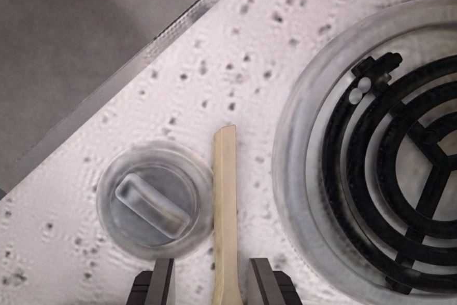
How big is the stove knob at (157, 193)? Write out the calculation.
Actual size ≈ 3.6 cm
Endpoints: (134, 242), (172, 164)
Apparent size = √((172 − 134)² + (242 − 164)²) = 87 px
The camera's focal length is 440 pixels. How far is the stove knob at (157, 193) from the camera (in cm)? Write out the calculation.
Depth = focal length × actual size / apparent size = 440 × 3.6 / 87 = 18.2 cm
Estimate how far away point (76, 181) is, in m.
0.194
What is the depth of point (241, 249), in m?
0.197
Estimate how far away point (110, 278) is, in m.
0.199
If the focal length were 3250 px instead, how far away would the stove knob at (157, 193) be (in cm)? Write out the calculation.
Depth = focal length × actual size / apparent size = 3250 × 3.6 / 87 = 134.5 cm
